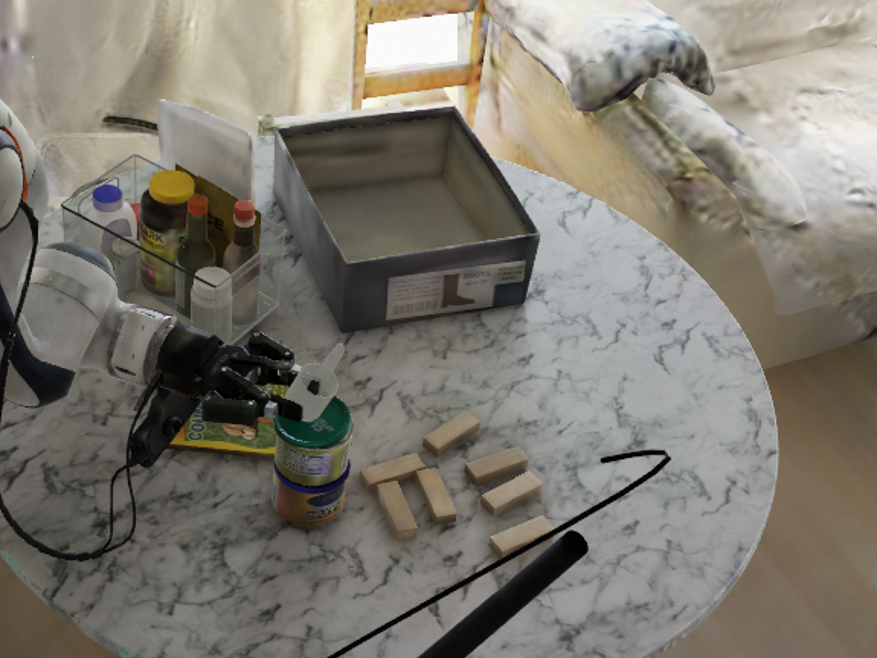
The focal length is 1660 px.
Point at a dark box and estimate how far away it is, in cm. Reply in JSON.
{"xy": [372, 212], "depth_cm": 235.3}
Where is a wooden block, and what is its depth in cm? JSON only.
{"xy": [426, 481], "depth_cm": 195.4}
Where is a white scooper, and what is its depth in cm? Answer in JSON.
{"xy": [313, 408], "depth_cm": 179.6}
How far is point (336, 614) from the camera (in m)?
1.811
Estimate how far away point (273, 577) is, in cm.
184.0
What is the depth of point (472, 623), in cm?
118.6
